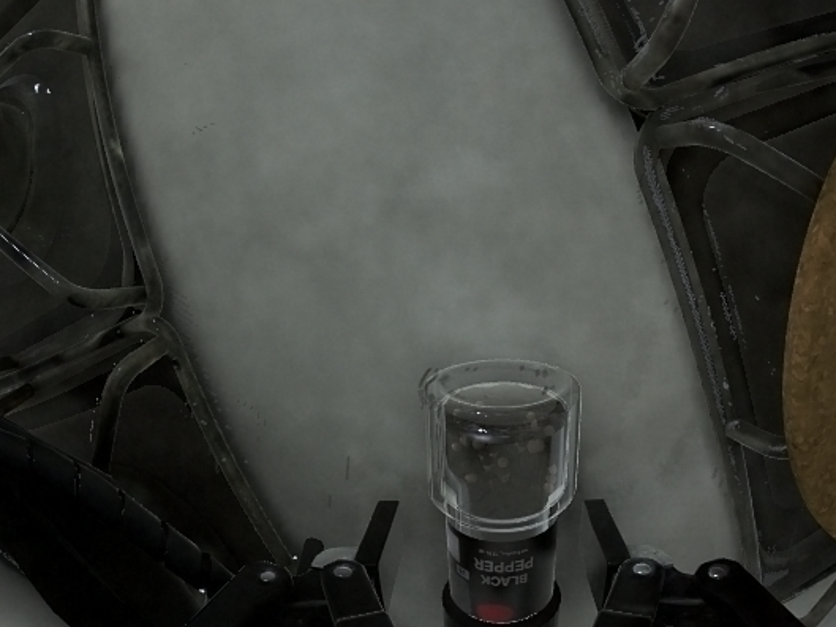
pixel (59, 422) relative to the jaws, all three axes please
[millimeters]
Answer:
left by 219mm; up by 0mm; forward by 31mm
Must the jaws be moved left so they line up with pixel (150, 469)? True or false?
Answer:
true
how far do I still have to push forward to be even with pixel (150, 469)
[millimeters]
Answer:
31mm
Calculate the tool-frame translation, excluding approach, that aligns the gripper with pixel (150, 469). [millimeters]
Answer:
left by 157mm; down by 14mm
